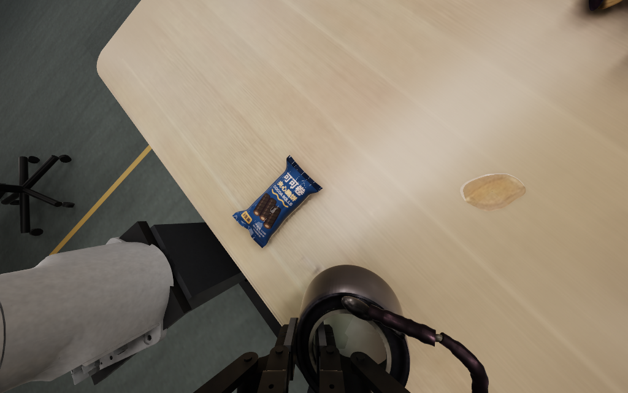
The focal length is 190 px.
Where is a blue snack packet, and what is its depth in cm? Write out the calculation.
Location: (287, 192)
Edges: (248, 229), (305, 172)
Apparent size = sqrt((305 - 248)**2 + (229 - 172)**2) = 81 px
Actual size ~ 11.1 cm
Distance from the camera = focal length * actual size / apparent size = 190 * 11.1 / 81 = 26.0 cm
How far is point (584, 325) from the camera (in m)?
0.194
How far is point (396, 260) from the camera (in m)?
0.237
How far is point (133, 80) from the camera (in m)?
0.365
